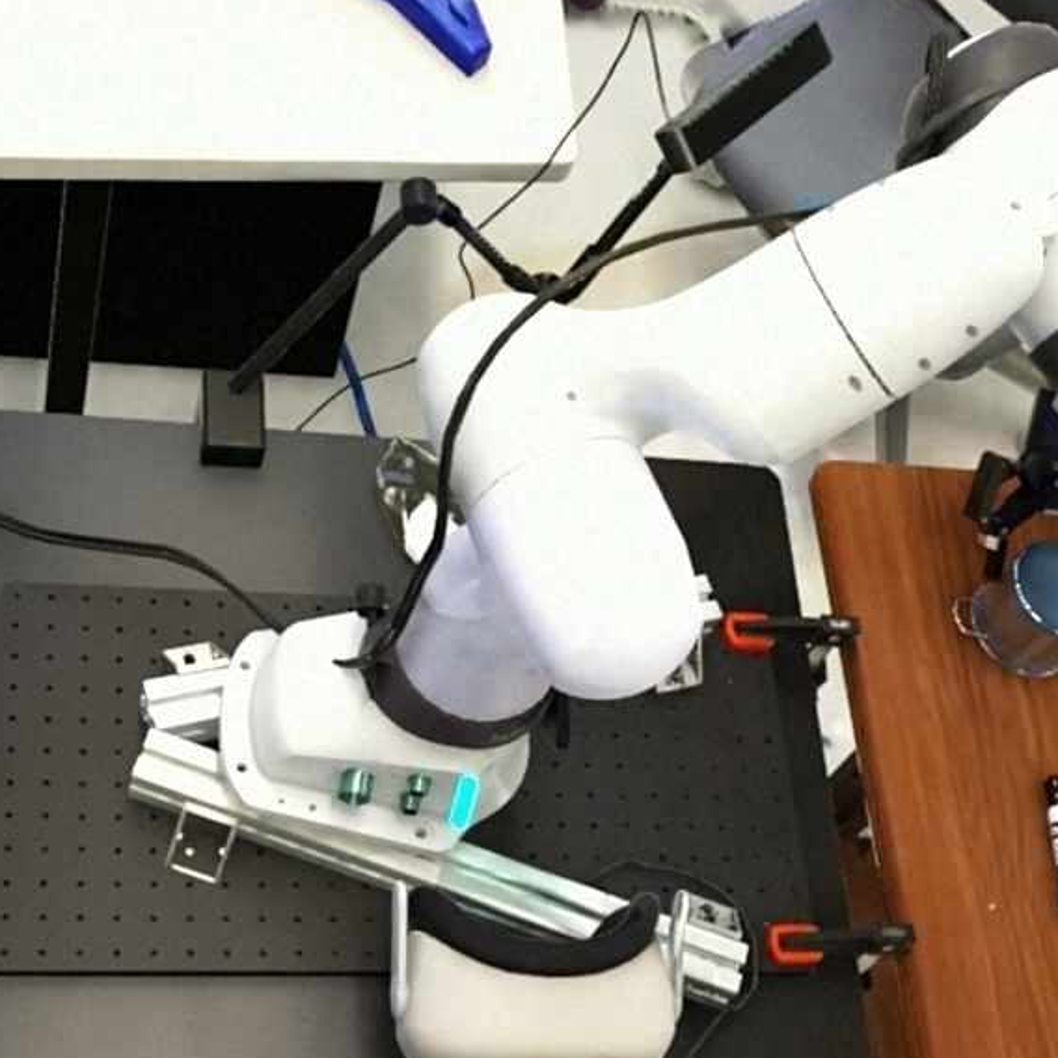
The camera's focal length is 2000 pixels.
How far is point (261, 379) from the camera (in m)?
1.617
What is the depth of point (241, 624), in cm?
153.0
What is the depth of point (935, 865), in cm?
155.6
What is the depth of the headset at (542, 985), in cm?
135.2
